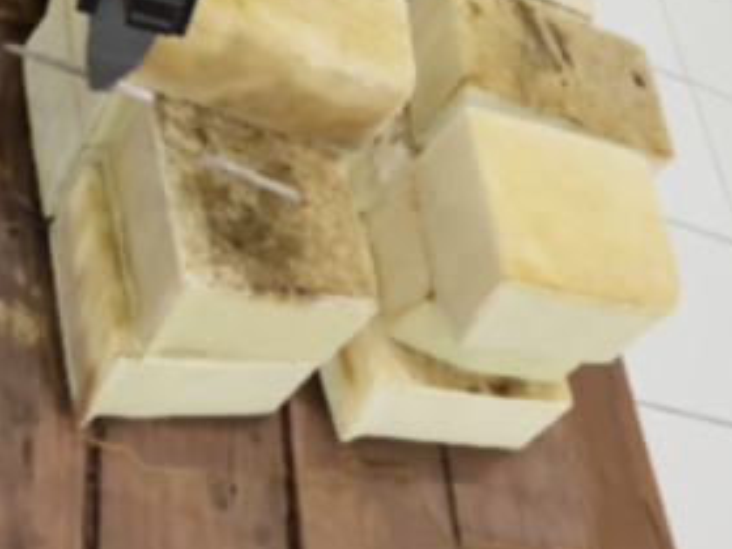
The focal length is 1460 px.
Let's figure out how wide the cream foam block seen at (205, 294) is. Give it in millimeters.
108
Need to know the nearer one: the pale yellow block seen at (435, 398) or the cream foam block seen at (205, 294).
cream foam block
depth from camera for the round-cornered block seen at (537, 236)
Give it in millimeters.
663
